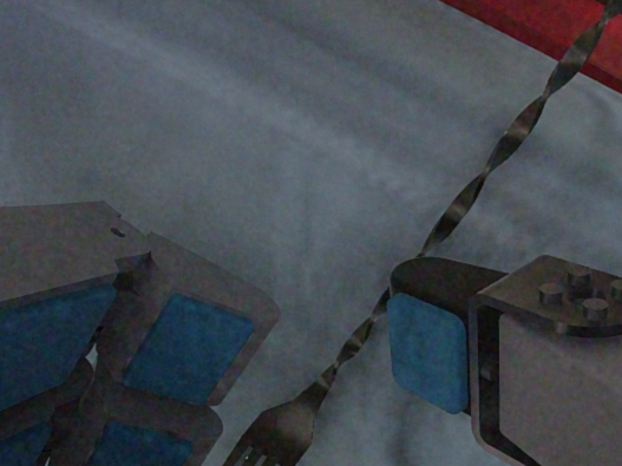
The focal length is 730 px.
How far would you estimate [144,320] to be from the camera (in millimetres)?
140

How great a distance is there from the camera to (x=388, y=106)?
6.73 inches

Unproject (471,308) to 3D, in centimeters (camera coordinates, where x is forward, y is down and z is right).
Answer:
(12.9, 1.3, 2.9)

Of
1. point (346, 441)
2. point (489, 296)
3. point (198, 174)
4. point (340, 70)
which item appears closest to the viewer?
point (489, 296)

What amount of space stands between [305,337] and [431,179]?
6.1 centimetres

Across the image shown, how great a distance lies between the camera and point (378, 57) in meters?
0.173

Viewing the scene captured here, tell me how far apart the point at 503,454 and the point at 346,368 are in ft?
0.246

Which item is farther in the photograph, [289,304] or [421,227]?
[289,304]

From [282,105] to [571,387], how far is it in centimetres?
9.6

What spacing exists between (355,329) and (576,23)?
17.7cm

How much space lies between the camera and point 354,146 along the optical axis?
0.574 ft

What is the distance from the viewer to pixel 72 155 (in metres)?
0.201

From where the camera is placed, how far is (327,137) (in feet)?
0.578

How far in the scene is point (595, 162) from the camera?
0.563 ft

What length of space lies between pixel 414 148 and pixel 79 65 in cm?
8.7

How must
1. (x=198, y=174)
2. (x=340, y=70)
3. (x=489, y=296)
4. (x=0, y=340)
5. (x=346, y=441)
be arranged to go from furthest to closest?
1. (x=346, y=441)
2. (x=198, y=174)
3. (x=340, y=70)
4. (x=489, y=296)
5. (x=0, y=340)

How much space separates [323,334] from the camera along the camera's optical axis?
203 mm

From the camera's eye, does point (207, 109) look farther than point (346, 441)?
No

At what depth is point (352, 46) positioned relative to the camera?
173mm

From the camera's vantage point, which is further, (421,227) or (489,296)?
(421,227)

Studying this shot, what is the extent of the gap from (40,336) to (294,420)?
0.117m

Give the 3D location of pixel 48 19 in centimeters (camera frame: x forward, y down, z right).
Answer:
(18.6, -5.3, -6.5)

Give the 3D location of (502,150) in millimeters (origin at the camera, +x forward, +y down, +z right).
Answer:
(164, -18, 43)
